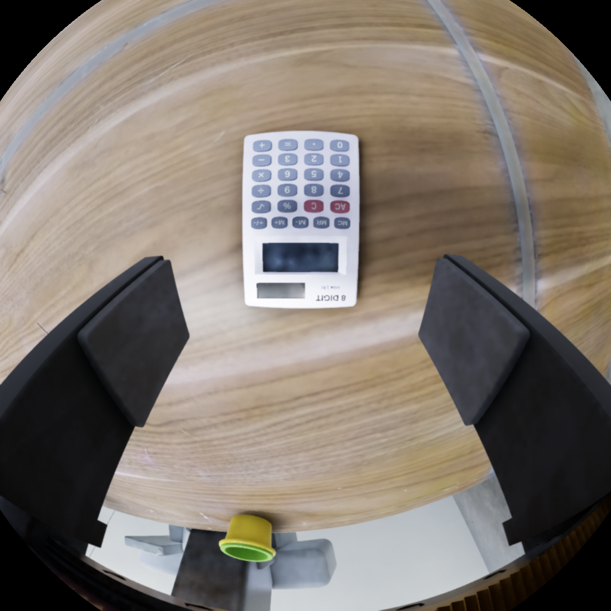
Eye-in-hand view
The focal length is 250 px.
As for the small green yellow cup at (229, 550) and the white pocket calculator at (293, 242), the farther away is the small green yellow cup.
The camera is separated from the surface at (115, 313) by 0.040 metres.
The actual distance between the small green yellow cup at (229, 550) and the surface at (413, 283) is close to 0.287 metres.
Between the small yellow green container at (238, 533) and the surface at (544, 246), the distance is 0.344 metres.
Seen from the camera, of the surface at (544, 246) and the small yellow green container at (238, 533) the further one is the small yellow green container at (238, 533).
